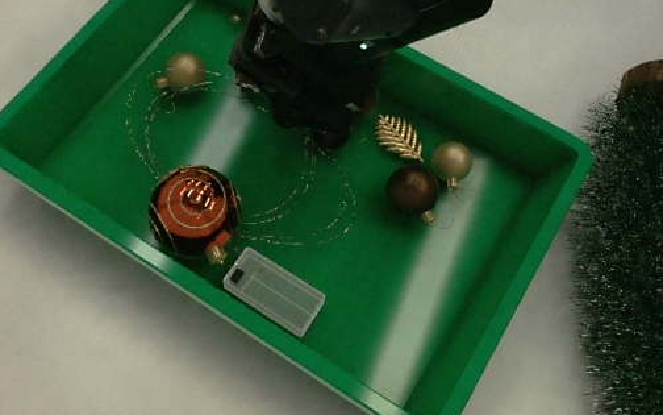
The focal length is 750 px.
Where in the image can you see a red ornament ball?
(203, 220)

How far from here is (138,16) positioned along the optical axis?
58.8cm

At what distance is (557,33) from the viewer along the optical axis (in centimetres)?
66.5

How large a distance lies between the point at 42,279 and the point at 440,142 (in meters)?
0.32

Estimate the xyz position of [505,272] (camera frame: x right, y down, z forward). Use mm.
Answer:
(119, 44, 521)

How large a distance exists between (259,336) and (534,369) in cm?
20.4

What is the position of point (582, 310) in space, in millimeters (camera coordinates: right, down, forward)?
(184, 75, 565)

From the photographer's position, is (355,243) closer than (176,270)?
No

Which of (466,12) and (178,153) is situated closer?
(466,12)

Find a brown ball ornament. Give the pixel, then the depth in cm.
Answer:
(416, 181), 54.0 cm

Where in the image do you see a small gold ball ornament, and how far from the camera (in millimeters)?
(174,78), 575 millimeters

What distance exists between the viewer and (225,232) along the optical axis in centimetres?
50.8

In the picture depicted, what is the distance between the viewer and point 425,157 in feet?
1.95

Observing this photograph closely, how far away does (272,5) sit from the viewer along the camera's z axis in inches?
17.63

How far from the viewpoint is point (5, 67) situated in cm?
60.9

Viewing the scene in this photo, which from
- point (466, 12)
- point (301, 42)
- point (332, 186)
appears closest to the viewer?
point (466, 12)

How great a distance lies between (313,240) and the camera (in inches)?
21.99

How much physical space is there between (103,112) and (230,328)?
0.20 metres

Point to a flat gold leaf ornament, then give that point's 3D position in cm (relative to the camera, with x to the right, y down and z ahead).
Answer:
[387,125], at (4.4, -6.4, 59.4)

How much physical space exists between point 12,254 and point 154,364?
135 millimetres

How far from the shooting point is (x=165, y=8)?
61.1 cm
